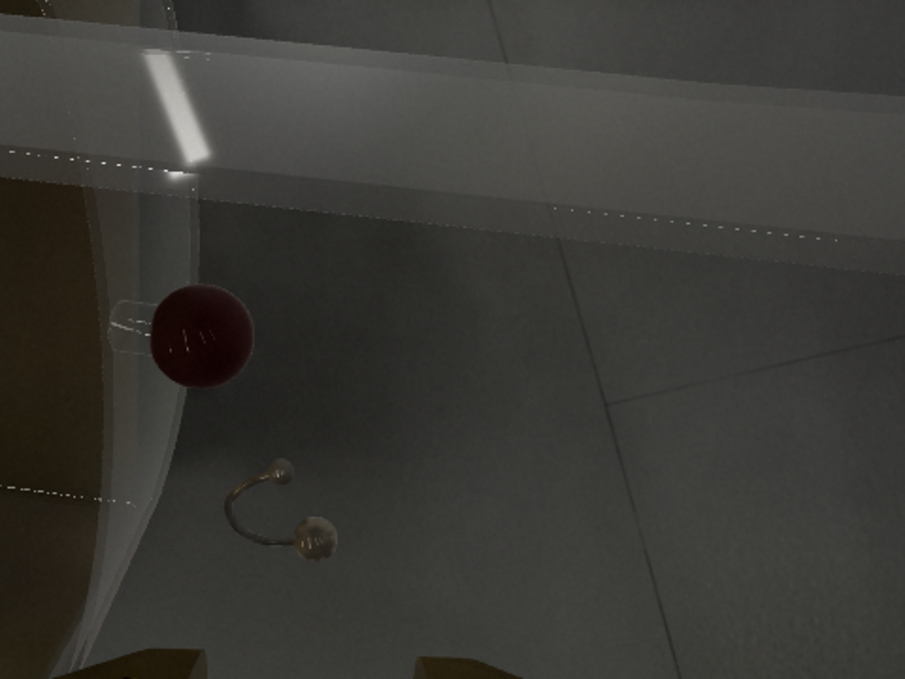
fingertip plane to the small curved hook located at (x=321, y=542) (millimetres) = 21
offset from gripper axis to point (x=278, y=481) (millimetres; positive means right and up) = (-4, 11)
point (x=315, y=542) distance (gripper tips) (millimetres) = 21
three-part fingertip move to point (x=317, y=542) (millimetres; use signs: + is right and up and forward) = (0, 2, 21)
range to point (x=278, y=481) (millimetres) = 106
